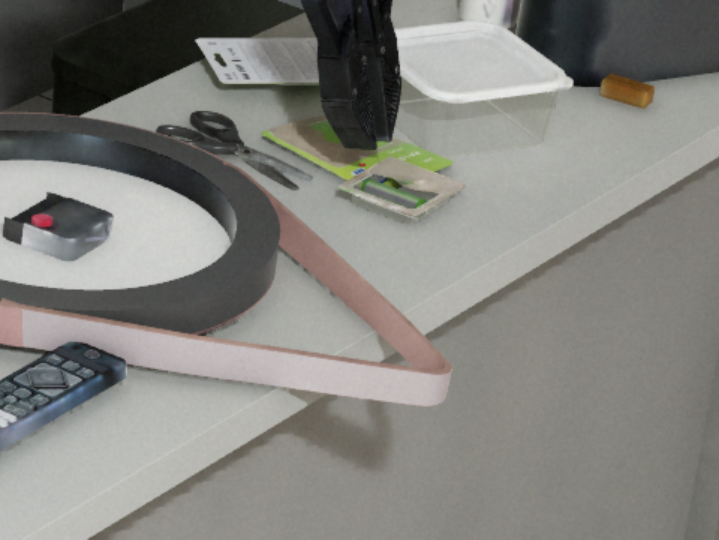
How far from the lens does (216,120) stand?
9.324ft

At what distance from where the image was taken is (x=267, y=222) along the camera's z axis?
261.8 cm

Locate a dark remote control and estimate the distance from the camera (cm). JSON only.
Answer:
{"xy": [69, 380], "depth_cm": 241.9}

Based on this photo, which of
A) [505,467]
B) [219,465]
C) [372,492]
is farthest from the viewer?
[505,467]

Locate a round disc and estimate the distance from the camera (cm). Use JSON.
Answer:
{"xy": [59, 225], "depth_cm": 258.6}

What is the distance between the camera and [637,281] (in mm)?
3069

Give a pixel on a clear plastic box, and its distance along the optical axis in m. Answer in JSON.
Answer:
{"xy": [435, 116], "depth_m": 2.815}

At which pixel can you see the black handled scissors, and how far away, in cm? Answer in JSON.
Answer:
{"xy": [262, 165], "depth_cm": 278.0}

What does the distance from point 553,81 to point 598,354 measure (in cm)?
29.8

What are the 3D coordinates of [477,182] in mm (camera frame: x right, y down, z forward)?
(86, -64, 2807)

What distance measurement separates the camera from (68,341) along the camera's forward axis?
8.096ft

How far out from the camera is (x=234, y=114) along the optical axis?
2.864 metres

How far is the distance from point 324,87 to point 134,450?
1.336 ft

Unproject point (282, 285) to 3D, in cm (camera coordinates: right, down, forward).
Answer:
(-5.3, 1.1, 261.7)

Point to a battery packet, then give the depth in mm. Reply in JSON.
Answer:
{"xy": [264, 66], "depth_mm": 2910}

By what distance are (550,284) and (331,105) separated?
0.313 m

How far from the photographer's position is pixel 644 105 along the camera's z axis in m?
2.962

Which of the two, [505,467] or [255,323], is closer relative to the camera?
[255,323]

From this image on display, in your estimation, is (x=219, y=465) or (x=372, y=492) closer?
(x=219, y=465)

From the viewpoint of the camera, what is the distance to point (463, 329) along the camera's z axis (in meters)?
2.829

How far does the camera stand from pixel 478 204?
2.773 meters

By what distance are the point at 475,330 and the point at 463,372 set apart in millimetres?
33
